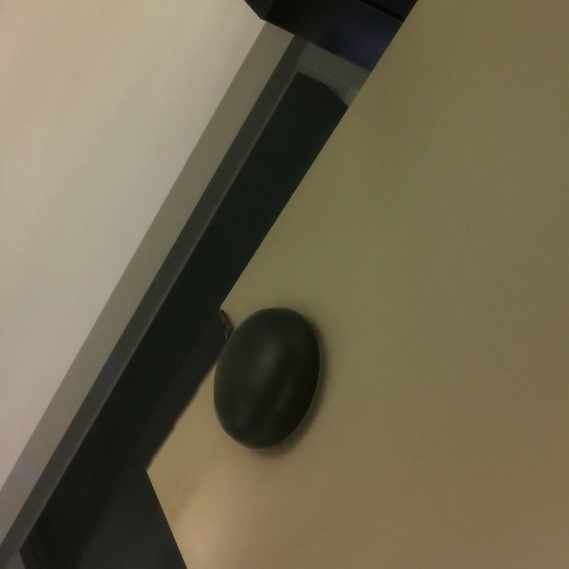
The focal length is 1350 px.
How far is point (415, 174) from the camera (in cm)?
76.5
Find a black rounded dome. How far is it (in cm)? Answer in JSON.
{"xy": [288, 353], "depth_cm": 77.6}
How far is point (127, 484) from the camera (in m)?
2.281
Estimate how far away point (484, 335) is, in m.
0.685
